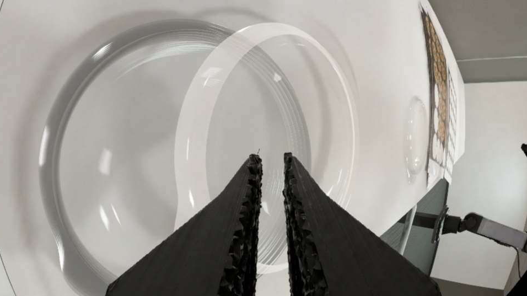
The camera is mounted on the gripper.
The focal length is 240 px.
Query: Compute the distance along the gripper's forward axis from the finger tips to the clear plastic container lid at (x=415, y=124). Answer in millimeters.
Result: 226 mm
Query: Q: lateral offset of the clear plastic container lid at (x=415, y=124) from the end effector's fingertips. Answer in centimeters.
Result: 24.1 cm right
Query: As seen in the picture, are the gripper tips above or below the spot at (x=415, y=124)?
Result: below
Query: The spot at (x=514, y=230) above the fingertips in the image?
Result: no
